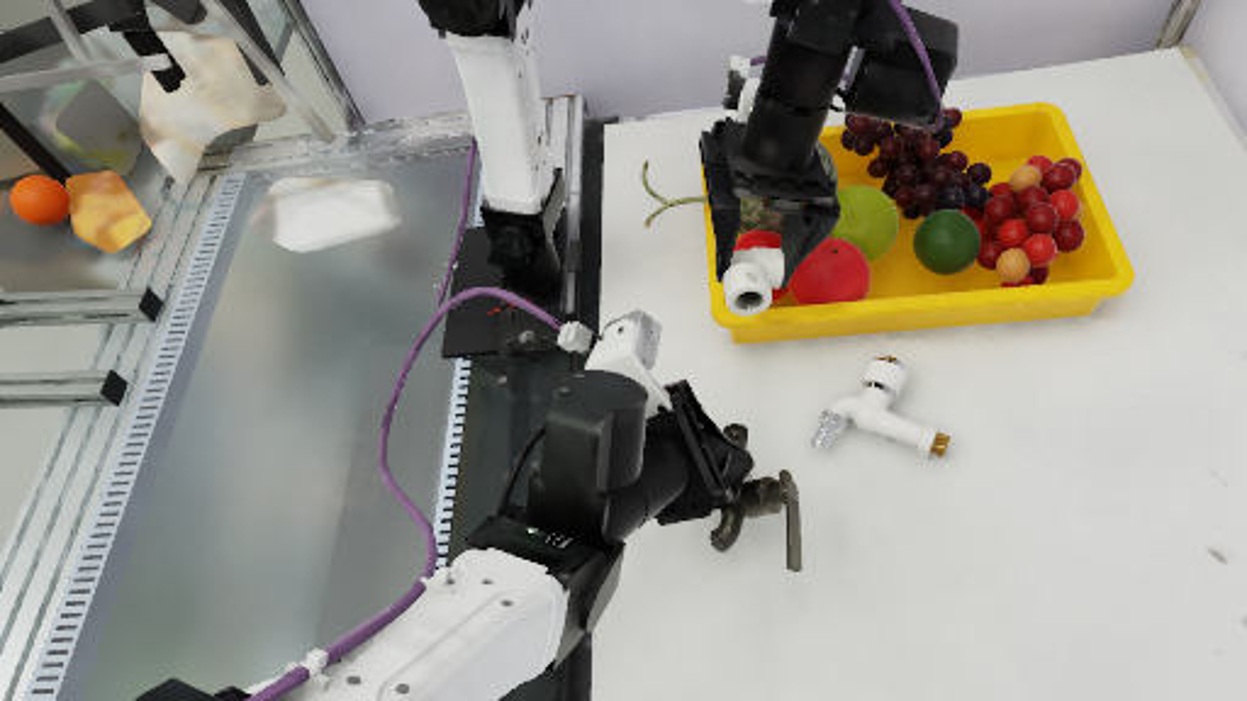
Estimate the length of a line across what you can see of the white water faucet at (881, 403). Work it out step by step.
True size ≈ 7.2 cm
Opposite edges: (880, 433), (883, 355)
Apparent size = sqrt((883 - 880)^2 + (433 - 355)^2) = 78 px
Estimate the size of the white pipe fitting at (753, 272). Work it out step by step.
True size ≈ 5.5 cm
Opposite edges: (753, 248), (753, 313)
Apparent size = 313 - 248 = 65 px
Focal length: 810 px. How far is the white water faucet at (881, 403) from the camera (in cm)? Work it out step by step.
Depth = focal length * true size / apparent size = 810 * 7.2 / 78 = 74.8 cm
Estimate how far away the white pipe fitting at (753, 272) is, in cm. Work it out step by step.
Depth = focal length * true size / apparent size = 810 * 5.5 / 65 = 68.5 cm
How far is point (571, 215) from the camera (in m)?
0.951
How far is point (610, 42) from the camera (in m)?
1.008
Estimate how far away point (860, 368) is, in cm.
77.4
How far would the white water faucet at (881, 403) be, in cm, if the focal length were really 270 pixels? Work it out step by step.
Depth = focal length * true size / apparent size = 270 * 7.2 / 78 = 24.9 cm
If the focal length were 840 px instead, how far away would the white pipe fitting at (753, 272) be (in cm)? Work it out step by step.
Depth = focal length * true size / apparent size = 840 * 5.5 / 65 = 71.1 cm
